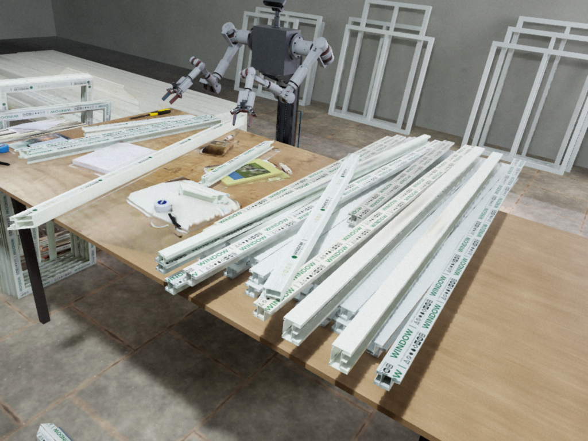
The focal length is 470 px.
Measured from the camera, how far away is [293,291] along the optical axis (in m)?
1.154

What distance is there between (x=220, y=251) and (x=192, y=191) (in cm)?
56.3

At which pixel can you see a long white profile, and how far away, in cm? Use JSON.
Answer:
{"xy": [185, 145], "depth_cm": 228.7}

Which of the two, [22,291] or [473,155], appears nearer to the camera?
[473,155]

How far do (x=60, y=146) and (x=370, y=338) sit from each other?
174.4 cm

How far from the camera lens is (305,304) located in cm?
110.6

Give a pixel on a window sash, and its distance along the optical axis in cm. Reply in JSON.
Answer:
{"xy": [10, 283], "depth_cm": 269.2}

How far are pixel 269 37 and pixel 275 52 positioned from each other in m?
0.106

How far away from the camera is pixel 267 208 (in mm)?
1539

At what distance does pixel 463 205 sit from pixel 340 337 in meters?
0.892

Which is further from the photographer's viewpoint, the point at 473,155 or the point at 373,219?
the point at 473,155

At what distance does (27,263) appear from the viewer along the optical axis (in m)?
2.377

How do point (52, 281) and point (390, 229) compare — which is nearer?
point (390, 229)

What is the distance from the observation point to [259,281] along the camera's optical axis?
1335 mm

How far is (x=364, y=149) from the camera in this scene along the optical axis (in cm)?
232.5

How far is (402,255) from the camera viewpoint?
1467 mm

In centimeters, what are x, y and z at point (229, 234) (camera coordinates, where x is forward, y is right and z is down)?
(142.8, -19.6, 4.3)

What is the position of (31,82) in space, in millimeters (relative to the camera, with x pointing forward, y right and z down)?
(2409, -1352, -710)

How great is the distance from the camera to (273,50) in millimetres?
3031
